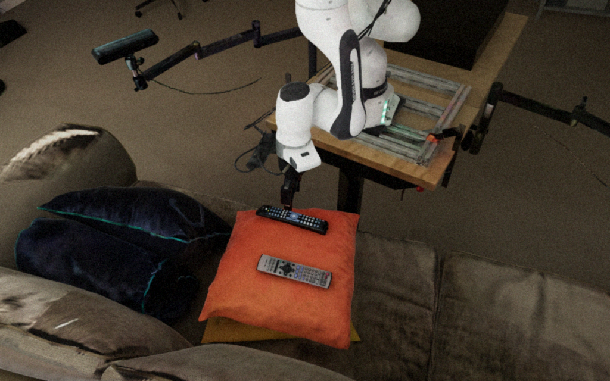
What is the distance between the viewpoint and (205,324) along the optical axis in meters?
1.264

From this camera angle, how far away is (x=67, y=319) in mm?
857

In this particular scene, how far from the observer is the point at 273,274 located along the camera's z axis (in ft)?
3.660

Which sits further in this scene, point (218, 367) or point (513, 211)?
point (513, 211)

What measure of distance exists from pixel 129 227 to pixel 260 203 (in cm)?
112.9

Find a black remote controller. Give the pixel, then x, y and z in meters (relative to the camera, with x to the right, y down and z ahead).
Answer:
(323, 227), at (0.053, 0.106, 1.230)

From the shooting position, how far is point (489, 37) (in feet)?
5.721

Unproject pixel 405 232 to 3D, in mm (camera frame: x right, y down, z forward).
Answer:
(483, 202, 2086)

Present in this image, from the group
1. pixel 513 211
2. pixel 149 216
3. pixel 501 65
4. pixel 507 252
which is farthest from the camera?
pixel 513 211

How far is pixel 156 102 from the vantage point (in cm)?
286.1

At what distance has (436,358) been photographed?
1.197 m

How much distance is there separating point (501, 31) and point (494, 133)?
33.90 inches

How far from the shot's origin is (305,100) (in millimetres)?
964

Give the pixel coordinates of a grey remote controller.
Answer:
[320,277]

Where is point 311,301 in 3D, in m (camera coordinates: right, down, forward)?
(0.016, 0.279, 1.089)

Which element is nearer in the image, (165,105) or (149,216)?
(149,216)

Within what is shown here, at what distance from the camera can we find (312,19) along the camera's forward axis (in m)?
0.872

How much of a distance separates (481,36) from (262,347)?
53.28 inches

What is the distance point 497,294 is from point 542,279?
6.69 inches

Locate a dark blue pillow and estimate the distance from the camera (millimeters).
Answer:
[175, 212], 1168 millimeters
